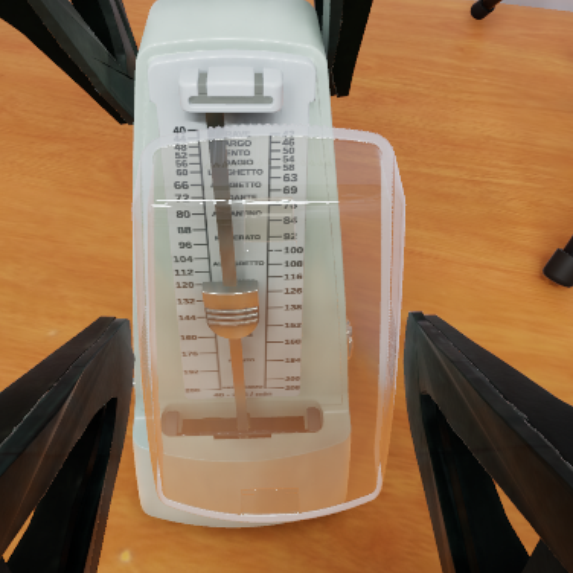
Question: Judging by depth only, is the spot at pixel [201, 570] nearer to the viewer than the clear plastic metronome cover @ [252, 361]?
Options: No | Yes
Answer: No

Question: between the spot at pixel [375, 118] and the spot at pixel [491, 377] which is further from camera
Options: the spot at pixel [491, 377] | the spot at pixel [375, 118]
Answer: the spot at pixel [375, 118]

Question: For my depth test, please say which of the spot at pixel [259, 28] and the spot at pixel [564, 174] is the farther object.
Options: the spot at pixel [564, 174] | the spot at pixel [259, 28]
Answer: the spot at pixel [564, 174]

